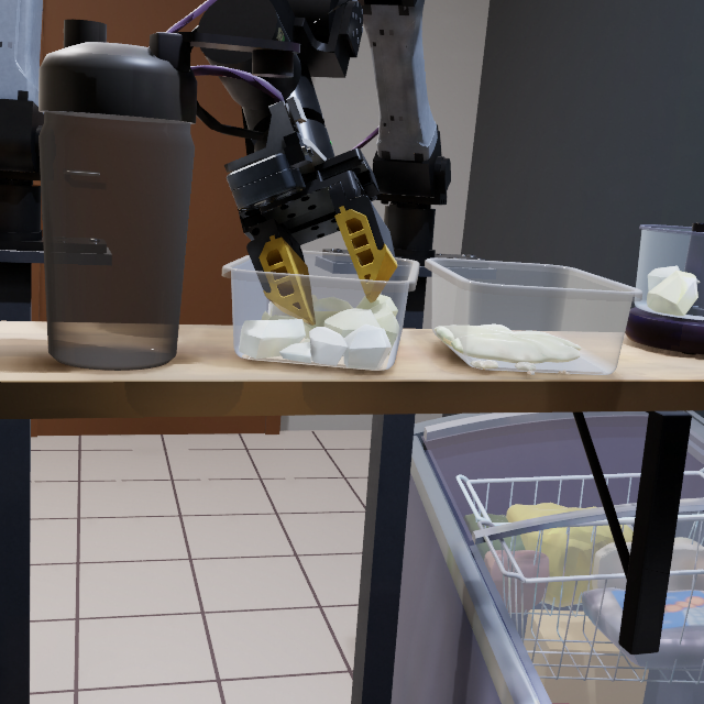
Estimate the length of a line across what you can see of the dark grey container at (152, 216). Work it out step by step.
True size ≈ 19.3 cm
Edges: (137, 369), (172, 33)
Size in pixels = √((172 − 137)² + (369 − 33)²) = 338 px
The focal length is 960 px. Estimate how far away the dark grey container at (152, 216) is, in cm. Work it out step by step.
Distance = focal length × true size ÷ size in pixels = 960 × 19.3 ÷ 338 = 54.8 cm
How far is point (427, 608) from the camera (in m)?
1.511
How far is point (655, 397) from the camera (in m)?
0.661
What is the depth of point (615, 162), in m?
2.358
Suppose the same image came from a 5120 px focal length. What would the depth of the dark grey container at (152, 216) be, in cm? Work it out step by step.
Distance = focal length × true size ÷ size in pixels = 5120 × 19.3 ÷ 338 = 292.4 cm
